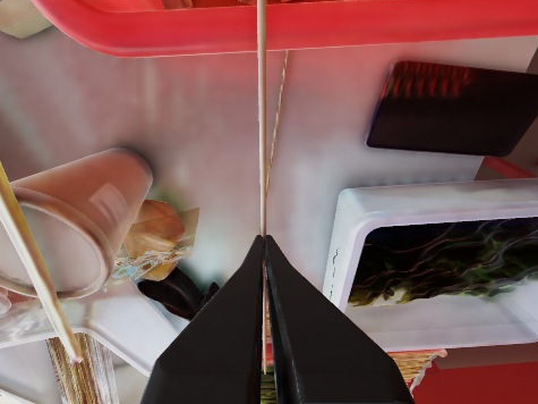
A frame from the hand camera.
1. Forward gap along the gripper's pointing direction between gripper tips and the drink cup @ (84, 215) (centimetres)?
About 2.1 cm.
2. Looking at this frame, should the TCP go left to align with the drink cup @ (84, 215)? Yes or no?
Yes.
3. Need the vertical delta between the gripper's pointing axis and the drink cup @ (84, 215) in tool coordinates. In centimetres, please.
0.3 cm up.
